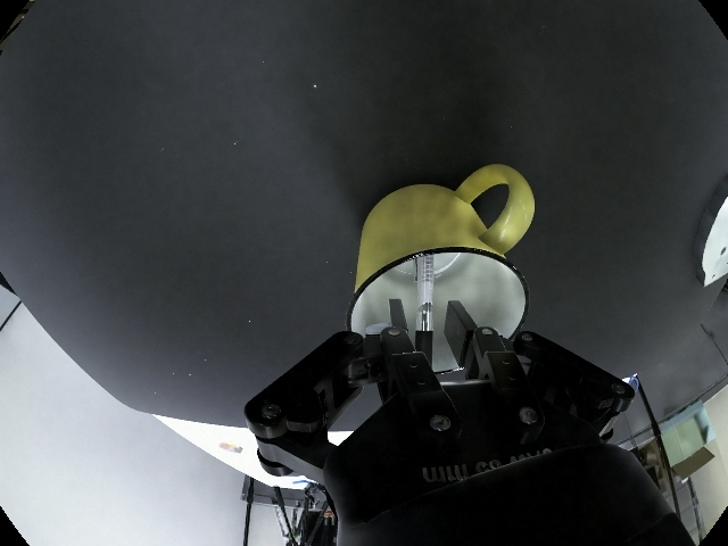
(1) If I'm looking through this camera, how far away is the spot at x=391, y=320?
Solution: Looks like 13.9 centimetres.
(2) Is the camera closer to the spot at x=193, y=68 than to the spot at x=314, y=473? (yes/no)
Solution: No
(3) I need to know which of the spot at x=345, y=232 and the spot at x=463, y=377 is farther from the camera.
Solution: The more distant is the spot at x=463, y=377.
